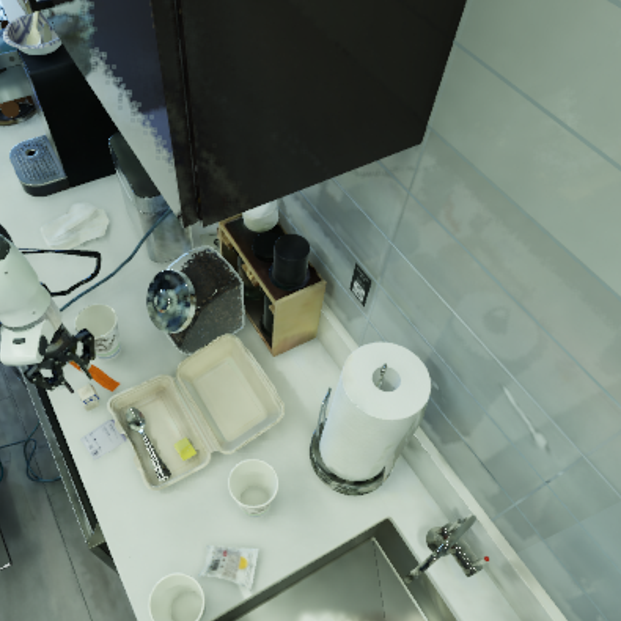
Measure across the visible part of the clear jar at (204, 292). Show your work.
Actual size ≈ 21.1 cm
Edges: (204, 247), (204, 345)
Size in the image = 345 − 247 = 98 px
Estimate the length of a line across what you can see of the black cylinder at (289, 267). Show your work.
Actual size ≈ 11.0 cm
Edges: (289, 234), (289, 290)
Size in the image = 290 − 234 = 56 px
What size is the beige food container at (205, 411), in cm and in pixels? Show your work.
Actual size ≈ 31.3 cm
Edges: (132, 447), (265, 373)
Size in the image = √((265 − 132)² + (447 − 373)²) = 152 px
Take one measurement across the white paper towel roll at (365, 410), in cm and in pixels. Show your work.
Actual size ≈ 13.8 cm
Edges: (333, 400), (418, 426)
Size in the image = √((418 − 333)² + (426 − 400)²) = 89 px
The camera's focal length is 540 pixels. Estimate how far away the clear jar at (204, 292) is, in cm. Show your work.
Distance from the camera = focal length × actual size ÷ size in the image = 540 × 21.1 ÷ 98 = 116.3 cm
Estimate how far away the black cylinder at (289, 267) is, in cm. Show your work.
Distance from the camera = focal length × actual size ÷ size in the image = 540 × 11.0 ÷ 56 = 106.1 cm
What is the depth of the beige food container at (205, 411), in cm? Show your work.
Distance from the camera = focal length × actual size ÷ size in the image = 540 × 31.3 ÷ 152 = 111.2 cm
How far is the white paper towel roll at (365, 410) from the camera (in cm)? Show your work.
Distance from the camera = focal length × actual size ÷ size in the image = 540 × 13.8 ÷ 89 = 83.7 cm
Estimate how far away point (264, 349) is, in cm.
124.1
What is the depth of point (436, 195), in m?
0.725
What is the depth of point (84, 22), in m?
0.645
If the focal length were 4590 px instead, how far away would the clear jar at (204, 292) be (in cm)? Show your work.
Distance from the camera = focal length × actual size ÷ size in the image = 4590 × 21.1 ÷ 98 = 988.3 cm
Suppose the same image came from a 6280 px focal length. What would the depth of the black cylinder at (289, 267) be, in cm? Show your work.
Distance from the camera = focal length × actual size ÷ size in the image = 6280 × 11.0 ÷ 56 = 1233.6 cm
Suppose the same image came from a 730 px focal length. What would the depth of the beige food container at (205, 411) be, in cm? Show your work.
Distance from the camera = focal length × actual size ÷ size in the image = 730 × 31.3 ÷ 152 = 150.3 cm
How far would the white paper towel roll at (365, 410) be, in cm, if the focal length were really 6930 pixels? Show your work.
Distance from the camera = focal length × actual size ÷ size in the image = 6930 × 13.8 ÷ 89 = 1074.5 cm
